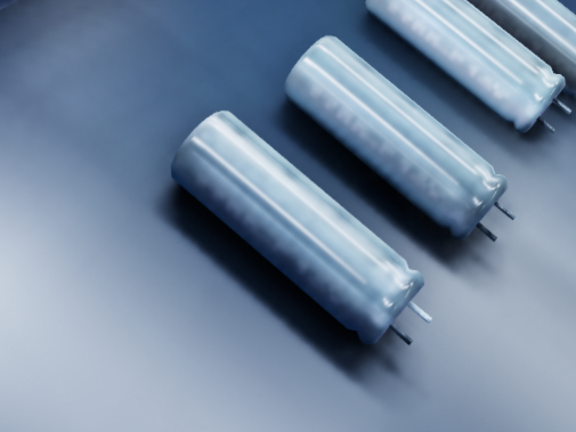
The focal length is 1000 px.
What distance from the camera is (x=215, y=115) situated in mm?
150

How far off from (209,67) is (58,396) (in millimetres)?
69

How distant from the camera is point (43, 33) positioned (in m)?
0.17

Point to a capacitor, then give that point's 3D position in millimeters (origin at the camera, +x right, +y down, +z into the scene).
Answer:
(424, 178), at (23, -6, 164)

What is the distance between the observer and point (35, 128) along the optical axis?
154mm

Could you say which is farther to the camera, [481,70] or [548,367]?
[481,70]

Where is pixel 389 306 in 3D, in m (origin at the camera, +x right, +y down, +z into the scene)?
(0.014, 0.013, 0.142)

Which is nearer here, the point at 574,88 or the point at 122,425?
the point at 122,425

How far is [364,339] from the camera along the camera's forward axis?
0.15 meters

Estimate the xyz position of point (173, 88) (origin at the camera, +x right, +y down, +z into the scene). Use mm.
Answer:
(-19, -22, 169)

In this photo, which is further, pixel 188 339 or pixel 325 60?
pixel 325 60

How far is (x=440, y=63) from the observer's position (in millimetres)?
193

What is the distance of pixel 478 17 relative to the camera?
19.0 cm

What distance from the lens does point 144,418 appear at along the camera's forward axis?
13.2 centimetres

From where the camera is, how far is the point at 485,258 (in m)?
0.17
